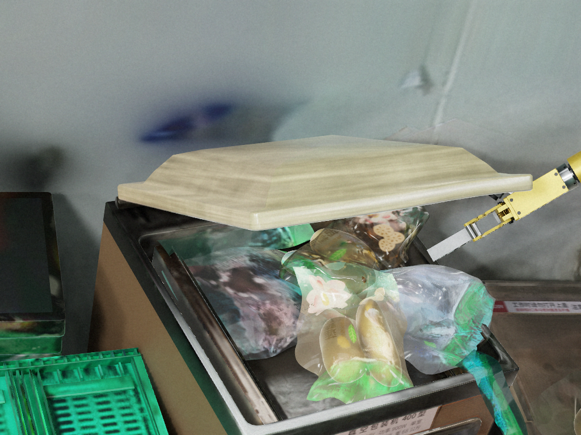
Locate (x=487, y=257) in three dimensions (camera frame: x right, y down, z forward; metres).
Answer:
(0.391, 0.079, 2.642)

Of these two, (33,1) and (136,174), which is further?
(136,174)

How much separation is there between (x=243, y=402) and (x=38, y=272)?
0.45 metres

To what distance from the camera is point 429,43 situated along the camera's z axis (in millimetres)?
2306

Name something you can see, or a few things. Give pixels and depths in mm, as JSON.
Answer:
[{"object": "produce packet", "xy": [366, 333], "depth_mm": 2046}, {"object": "clear bag", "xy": [440, 301], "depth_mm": 2167}]

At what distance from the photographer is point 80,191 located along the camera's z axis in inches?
95.18

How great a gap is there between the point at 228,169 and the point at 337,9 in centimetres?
45.1

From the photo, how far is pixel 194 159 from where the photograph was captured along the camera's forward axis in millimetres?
2056

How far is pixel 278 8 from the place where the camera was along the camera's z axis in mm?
2225

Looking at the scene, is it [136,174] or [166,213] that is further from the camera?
[136,174]

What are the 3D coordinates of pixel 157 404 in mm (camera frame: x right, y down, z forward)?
(-208, 292, 2077)

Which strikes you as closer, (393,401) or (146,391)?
(393,401)

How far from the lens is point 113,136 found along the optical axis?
2.35 metres

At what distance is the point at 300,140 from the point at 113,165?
1.307ft

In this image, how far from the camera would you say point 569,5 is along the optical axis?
2.29 metres

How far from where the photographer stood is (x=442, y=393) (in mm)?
2004

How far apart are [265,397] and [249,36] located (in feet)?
2.12

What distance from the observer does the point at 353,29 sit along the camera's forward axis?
2.27 m
